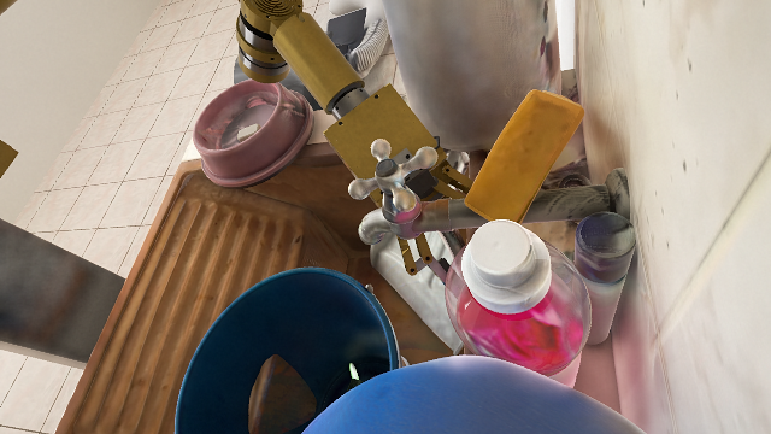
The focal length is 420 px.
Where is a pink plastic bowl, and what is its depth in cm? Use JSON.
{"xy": [277, 141], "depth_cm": 62.8}
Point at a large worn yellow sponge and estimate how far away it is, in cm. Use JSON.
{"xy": [531, 142], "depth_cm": 24.7}
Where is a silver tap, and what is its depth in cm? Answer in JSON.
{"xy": [388, 185], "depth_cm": 27.0}
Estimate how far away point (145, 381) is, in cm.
58.5
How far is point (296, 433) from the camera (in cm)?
67.0
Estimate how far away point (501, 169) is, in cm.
25.7
